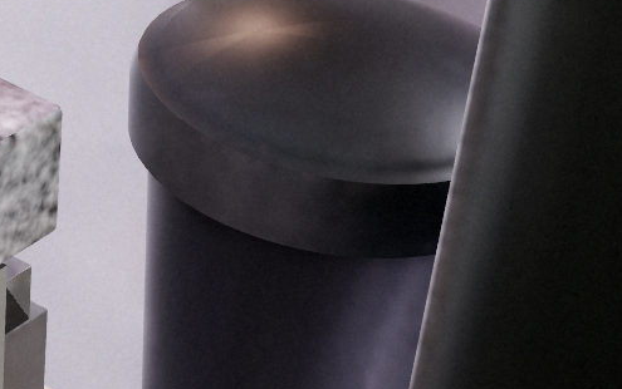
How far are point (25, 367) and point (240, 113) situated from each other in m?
0.64

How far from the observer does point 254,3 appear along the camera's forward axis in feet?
4.21

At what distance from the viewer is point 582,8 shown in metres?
0.61

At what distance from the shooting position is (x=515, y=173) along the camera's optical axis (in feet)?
2.13

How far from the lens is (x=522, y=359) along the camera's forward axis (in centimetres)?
68.0

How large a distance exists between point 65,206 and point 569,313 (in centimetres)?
91.4

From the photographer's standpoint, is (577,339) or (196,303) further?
(196,303)

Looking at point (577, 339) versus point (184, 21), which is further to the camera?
point (184, 21)

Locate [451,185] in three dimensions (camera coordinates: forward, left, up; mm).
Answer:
(687, -53, 4)

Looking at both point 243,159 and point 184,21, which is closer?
point 243,159

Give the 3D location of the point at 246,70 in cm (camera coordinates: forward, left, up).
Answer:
(121.4, 4.3, 8.2)

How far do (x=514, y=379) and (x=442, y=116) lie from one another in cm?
53.8

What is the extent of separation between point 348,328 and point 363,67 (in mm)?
178

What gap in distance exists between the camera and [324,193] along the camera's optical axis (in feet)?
3.82

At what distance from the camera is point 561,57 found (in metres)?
0.62

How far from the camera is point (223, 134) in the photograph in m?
1.18

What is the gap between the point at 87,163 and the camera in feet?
4.88
